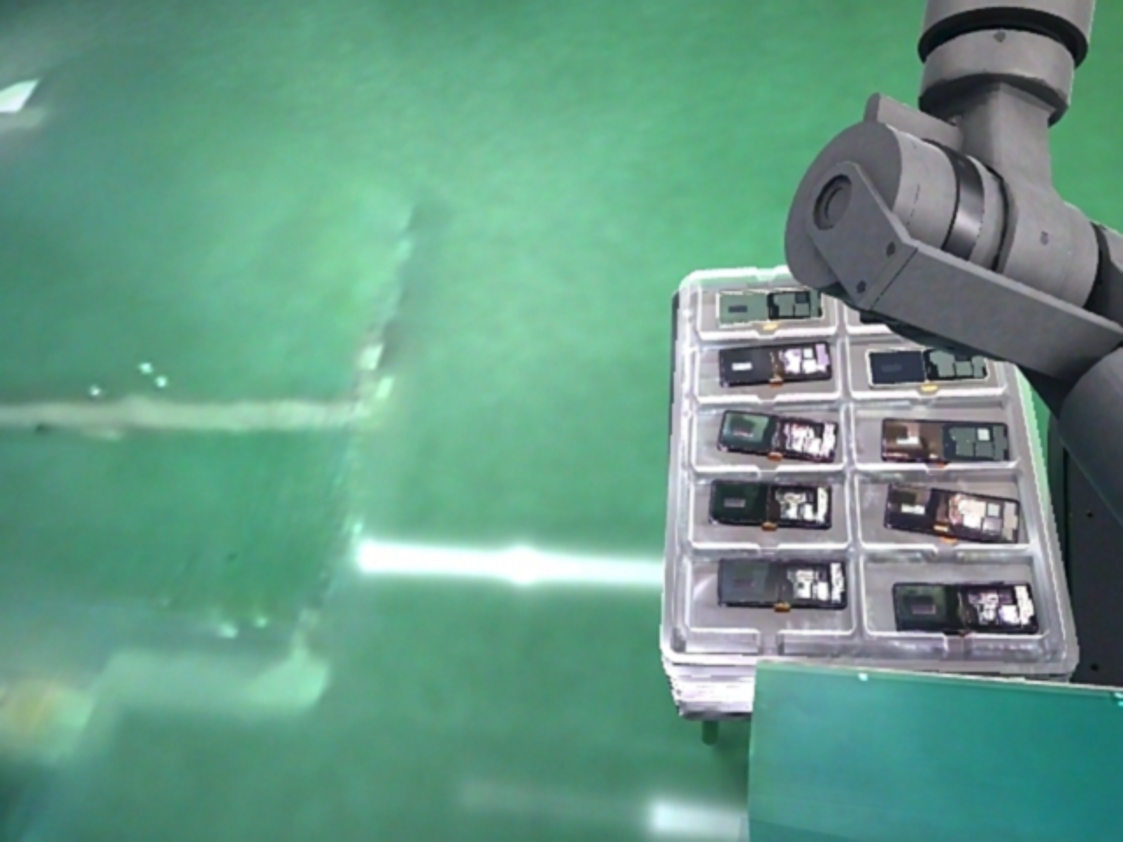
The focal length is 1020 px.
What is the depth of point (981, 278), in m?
0.401
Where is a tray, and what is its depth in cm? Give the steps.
Location: (837, 632)
Endpoints: (670, 462), (1045, 473)
Apparent span = sqrt((1045 - 670)**2 + (473 - 462)**2) = 375 px
Physical span ~ 37.9 cm
Distance from the camera = focal length * physical span / apparent span = 1020 * 37.9 / 375 = 103.1 cm
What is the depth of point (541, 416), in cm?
204.0
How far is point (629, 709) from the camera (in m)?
1.642
